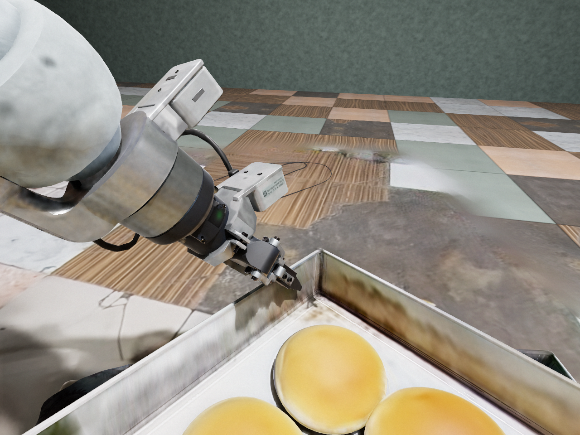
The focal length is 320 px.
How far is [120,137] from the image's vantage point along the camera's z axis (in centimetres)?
21.3

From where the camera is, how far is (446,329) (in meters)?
0.316

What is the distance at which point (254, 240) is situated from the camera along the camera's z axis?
11.02 inches

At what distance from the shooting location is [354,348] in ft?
1.034

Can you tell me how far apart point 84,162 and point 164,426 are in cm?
23.5

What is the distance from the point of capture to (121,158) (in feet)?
0.630

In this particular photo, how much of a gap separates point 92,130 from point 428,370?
361 millimetres

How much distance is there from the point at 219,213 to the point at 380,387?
20.9 cm

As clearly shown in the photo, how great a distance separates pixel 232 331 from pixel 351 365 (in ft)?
0.397

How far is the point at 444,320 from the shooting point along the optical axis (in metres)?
0.314

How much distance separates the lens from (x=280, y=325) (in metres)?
0.384

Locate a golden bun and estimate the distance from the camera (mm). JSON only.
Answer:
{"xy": [317, 389], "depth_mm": 280}

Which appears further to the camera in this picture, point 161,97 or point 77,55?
point 161,97

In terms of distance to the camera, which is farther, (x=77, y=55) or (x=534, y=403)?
(x=534, y=403)

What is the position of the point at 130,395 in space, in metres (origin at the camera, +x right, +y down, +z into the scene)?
(-0.128, 0.142, 0.260)

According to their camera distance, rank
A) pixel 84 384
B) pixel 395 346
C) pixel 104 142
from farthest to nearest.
1. pixel 84 384
2. pixel 395 346
3. pixel 104 142

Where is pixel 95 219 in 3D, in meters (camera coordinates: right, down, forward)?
(-0.120, 0.001, 0.200)

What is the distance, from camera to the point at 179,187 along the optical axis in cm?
21.7
